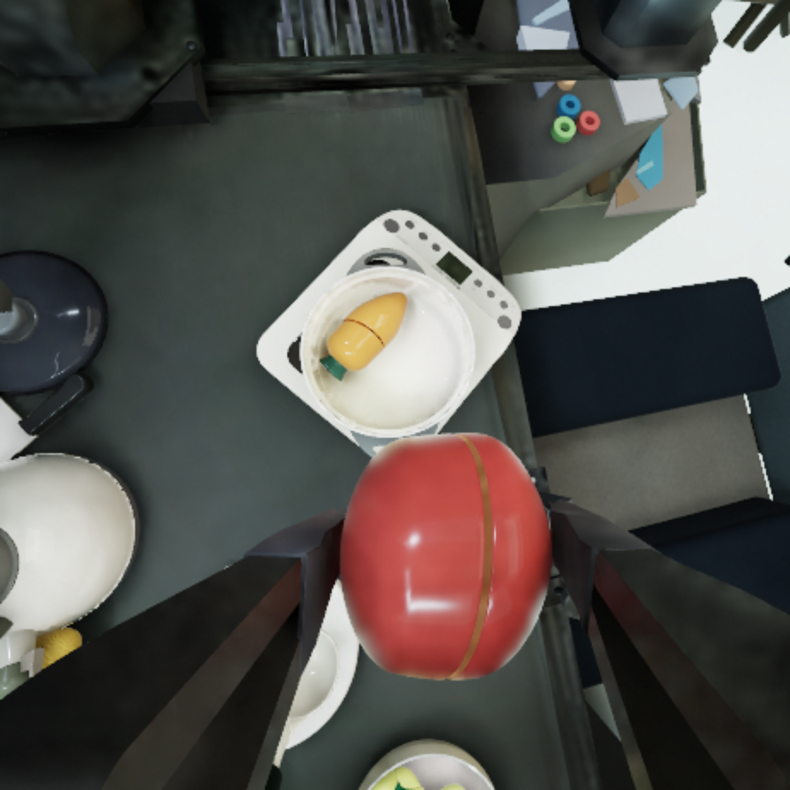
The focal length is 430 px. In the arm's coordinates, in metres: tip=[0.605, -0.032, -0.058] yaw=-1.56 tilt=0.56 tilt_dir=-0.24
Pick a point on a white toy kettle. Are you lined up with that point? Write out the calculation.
White toy kettle: at (50, 495)
Spot straight below the gripper: (438, 494)
Error right in the picture ≈ -0.236 m
Error up in the picture ≈ -0.024 m
Picture right, in the arm's axes = (cos(yaw), sin(yaw)) = (cos(-1.56), sin(-1.56)) = (0.011, -1.000)
Picture up, in the arm's axes = (-sin(yaw), cos(yaw)) = (1.000, 0.011)
Move = error right × picture right + error up × picture up = -0.236 × (0.011, -1.000) + (-0.024) × (1.000, 0.011) = (-0.027, 0.236) m
Target = tip + move = (0.605, -0.032) + (-0.027, 0.236) = (0.578, 0.204) m
Length of the move = √((-0.027)² + 0.236²) = 0.238 m
Lined up (within 0.02 m)? 0.238 ≥ 0.02, so no
